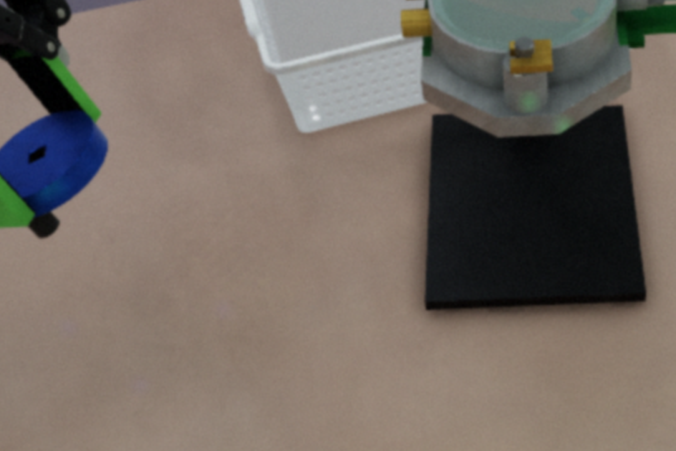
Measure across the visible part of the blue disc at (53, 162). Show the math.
True size ≈ 5.0 cm
Opposite edges: (21, 195), (94, 122)
Size in the image = sqrt((94 - 21)^2 + (195 - 122)^2) = 103 px
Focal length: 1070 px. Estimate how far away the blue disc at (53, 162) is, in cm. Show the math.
Depth = focal length * true size / size in the image = 1070 * 5.0 / 103 = 51.9 cm
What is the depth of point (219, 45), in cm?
88.2
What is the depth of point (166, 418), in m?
0.654
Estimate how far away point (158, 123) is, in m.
0.827
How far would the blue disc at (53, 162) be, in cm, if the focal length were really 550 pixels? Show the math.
Depth = focal length * true size / size in the image = 550 * 5.0 / 103 = 26.7 cm
